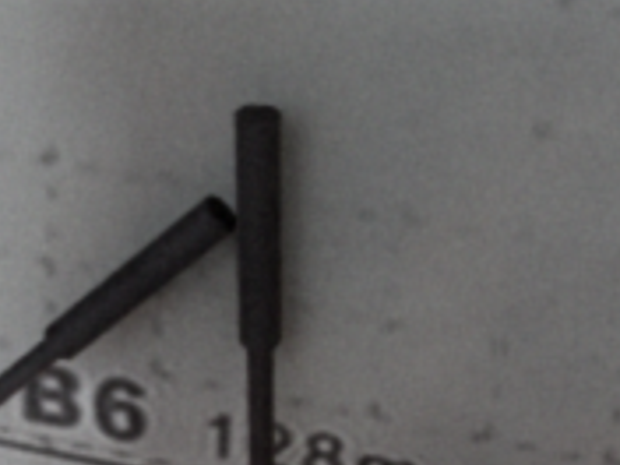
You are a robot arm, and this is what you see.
At what distance from the camera does pixel (258, 322) appear?
Answer: 11.3 cm
Estimate depth: pixel (12, 403).
Answer: 12.6 cm
I want to know how far pixel (523, 213) is from the camera.
Answer: 10.8 cm
Can you tell if pixel (255, 438) is more than 20 cm away from the camera? True or false?
Answer: false
Which of these two is further from the camera: pixel (47, 420), pixel (297, 82)?
Answer: pixel (47, 420)
